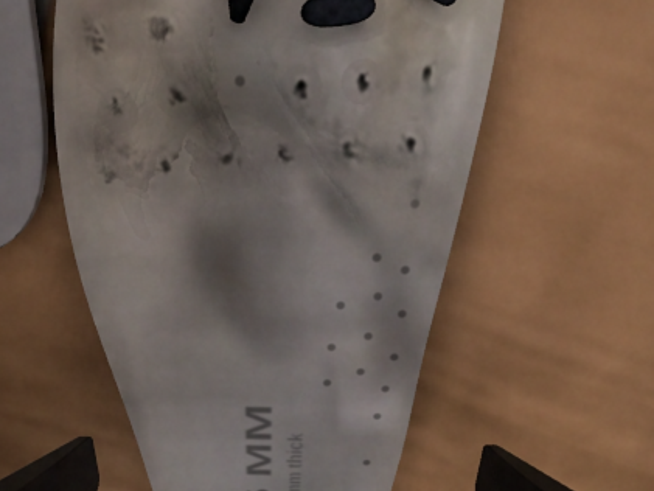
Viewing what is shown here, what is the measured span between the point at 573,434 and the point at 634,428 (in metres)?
0.016

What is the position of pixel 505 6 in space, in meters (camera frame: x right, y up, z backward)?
(0.034, 0.046, -0.100)

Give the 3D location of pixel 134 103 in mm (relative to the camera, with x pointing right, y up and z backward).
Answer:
(-37, 27, -90)

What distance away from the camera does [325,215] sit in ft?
0.324

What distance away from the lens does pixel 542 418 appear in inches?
5.15

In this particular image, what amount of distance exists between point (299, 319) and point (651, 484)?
119 mm

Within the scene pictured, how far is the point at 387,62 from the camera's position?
0.092 metres

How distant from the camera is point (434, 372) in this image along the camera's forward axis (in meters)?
0.124

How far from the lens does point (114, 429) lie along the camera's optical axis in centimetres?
12.2

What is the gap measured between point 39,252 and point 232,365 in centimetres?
5.3

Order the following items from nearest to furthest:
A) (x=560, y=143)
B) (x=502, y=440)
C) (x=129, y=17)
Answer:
1. (x=129, y=17)
2. (x=560, y=143)
3. (x=502, y=440)

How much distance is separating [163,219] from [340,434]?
2.69 inches

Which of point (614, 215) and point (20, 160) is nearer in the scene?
point (20, 160)

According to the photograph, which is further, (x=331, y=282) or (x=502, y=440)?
(x=502, y=440)

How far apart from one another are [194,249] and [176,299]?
1.3 cm

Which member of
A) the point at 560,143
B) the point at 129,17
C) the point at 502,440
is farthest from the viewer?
the point at 502,440

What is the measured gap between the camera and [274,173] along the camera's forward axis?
0.095m

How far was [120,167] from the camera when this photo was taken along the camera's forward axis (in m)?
0.093

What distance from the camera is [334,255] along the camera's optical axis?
0.101 metres

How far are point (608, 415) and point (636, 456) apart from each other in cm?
1.8

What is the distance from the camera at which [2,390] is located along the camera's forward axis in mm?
116

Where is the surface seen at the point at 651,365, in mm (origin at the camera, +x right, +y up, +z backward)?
(83, -32, -128)

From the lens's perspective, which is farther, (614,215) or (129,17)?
(614,215)
